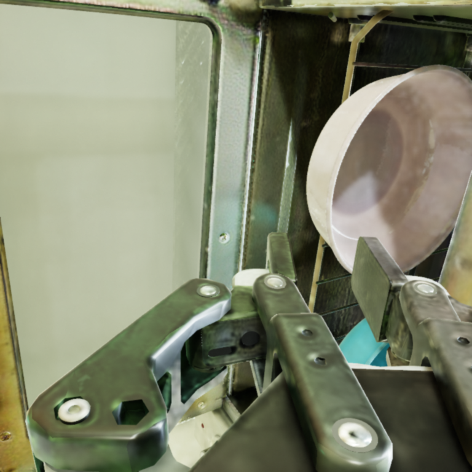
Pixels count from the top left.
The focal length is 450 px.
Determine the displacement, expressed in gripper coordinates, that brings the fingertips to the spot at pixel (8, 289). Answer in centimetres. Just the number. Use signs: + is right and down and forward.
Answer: (-17.3, 6.5, 9.0)
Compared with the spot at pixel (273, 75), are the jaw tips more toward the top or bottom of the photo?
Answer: bottom
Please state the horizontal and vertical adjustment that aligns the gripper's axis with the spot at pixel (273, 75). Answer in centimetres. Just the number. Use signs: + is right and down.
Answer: (-0.7, -5.7)
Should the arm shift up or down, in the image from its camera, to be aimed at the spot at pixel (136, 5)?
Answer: up
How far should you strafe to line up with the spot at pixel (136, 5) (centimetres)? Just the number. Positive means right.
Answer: -8.6
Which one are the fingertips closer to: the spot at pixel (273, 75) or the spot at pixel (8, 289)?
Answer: spot at pixel (273, 75)
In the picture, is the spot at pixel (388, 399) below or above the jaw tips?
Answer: below
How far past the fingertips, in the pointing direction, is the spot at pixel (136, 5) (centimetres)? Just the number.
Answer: 12.0
